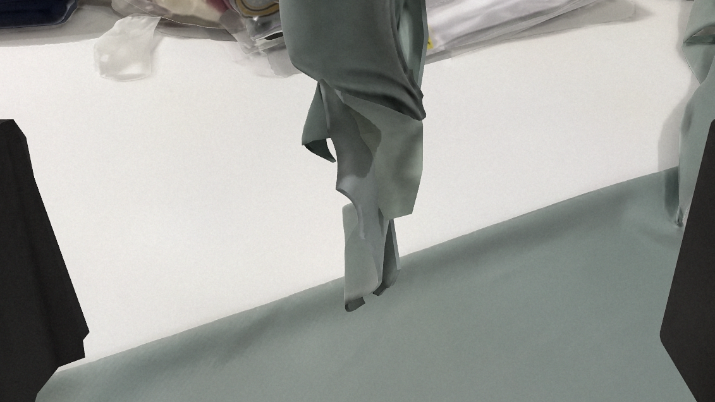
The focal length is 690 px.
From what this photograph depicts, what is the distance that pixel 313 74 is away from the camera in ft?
0.367

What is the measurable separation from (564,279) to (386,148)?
27.8 centimetres

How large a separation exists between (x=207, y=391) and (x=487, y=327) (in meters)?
0.139

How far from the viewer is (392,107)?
0.352ft

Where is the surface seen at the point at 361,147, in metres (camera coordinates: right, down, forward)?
(0.001, -0.009, 0.110)

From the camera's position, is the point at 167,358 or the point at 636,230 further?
the point at 636,230

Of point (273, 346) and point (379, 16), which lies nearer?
point (379, 16)

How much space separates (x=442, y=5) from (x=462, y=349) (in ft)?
1.010

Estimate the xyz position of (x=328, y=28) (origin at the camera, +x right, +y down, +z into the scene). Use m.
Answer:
(-0.004, -0.025, 0.099)

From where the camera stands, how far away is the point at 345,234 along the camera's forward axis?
0.155 metres

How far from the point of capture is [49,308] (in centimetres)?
6.8

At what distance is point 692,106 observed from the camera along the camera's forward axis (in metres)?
0.448

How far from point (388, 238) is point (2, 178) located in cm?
9.0

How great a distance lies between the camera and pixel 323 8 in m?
0.097

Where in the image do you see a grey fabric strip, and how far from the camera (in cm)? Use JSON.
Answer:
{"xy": [374, 129], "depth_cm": 11.1}

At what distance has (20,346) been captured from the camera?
6.3 cm

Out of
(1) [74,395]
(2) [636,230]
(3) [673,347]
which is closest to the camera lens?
(3) [673,347]

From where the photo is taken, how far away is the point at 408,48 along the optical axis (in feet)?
0.383
